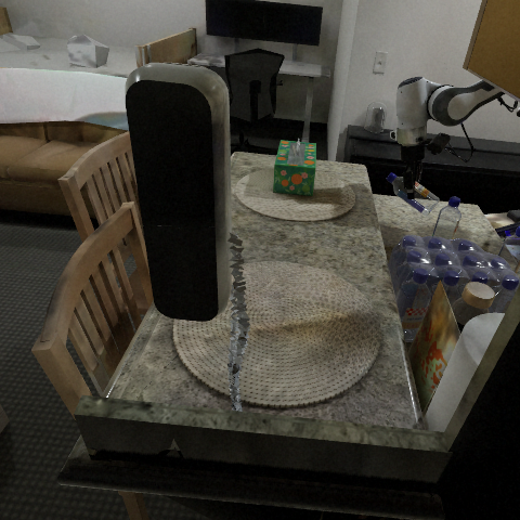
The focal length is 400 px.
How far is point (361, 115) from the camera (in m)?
2.542
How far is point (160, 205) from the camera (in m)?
0.314
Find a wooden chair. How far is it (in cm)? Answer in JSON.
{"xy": [80, 316], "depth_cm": 72.8}
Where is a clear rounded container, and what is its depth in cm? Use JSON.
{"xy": [377, 124], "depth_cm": 243.2}
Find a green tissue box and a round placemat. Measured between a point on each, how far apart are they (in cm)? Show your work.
Green tissue box: at (290, 168), depth ≈ 118.6 cm
Round placemat: at (260, 194), depth ≈ 121.5 cm
Gap in the image plane ≈ 11.7 cm
Depth gap = 121.5 - 118.6 = 2.9 cm
Total distance = √(gap in the image plane² + depth gap²) = √(11.7² + 2.9²) = 12.1 cm
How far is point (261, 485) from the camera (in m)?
0.528
